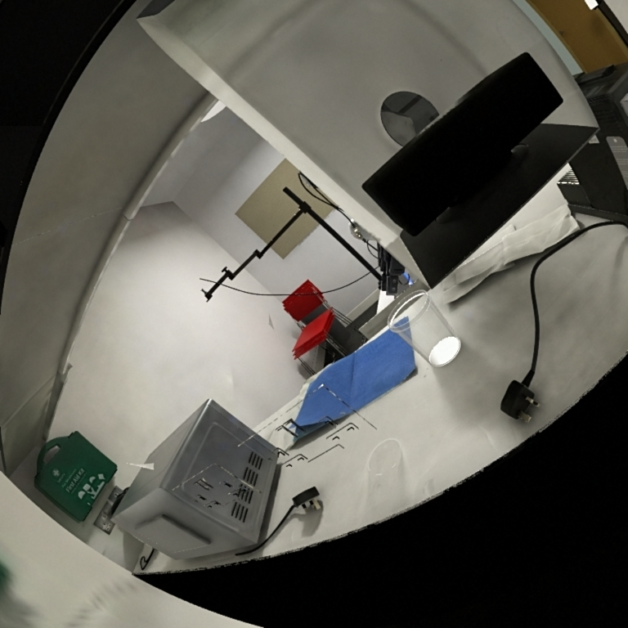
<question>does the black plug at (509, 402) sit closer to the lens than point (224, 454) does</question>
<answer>Yep.</answer>
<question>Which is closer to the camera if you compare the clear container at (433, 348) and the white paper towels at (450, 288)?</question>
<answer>clear container</answer>
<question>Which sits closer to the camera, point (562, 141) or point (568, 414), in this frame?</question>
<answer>point (562, 141)</answer>
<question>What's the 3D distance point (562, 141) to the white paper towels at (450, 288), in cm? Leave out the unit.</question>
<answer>55.9</answer>
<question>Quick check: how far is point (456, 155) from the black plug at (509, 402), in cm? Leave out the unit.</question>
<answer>30.1</answer>
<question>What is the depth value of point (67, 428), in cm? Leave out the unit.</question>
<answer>107.1</answer>
